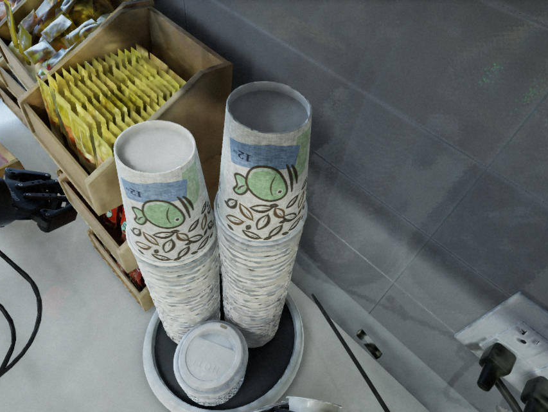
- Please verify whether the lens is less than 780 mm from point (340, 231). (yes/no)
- Yes.
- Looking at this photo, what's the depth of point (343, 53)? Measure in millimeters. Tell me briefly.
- It's about 317 mm away.
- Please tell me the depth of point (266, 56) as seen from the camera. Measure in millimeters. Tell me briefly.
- About 392 mm from the camera.
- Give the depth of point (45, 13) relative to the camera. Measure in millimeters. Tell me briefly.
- That's 492 mm.
